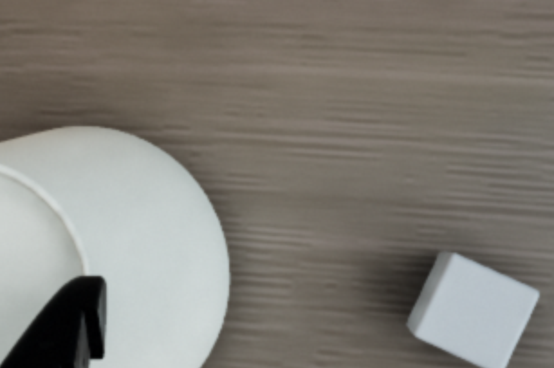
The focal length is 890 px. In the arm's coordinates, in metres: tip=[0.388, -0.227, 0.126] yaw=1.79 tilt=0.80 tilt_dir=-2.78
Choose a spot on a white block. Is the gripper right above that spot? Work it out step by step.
White block: at (452, 302)
Where the gripper would land: (261, 261)
Error right in the picture ≈ 0.041 m
Error up in the picture ≈ -0.007 m
Picture right, in the arm's axes = (cos(yaw), sin(yaw)) = (cos(1.79), sin(1.79)) = (-0.217, 0.976)
Picture up, in the arm's axes = (-sin(yaw), cos(yaw)) = (-0.976, -0.217)
Move = error right × picture right + error up × picture up = 0.041 × (-0.217, 0.976) + (-0.007) × (-0.976, -0.217) = (-0.002, 0.042) m
Target = tip + move = (0.388, -0.227) + (-0.002, 0.042) = (0.386, -0.185) m
Distance to move = √((-0.002)² + 0.042²) = 0.042 m
Lined up (within 0.02 m)? 0.042 ≥ 0.02, so no
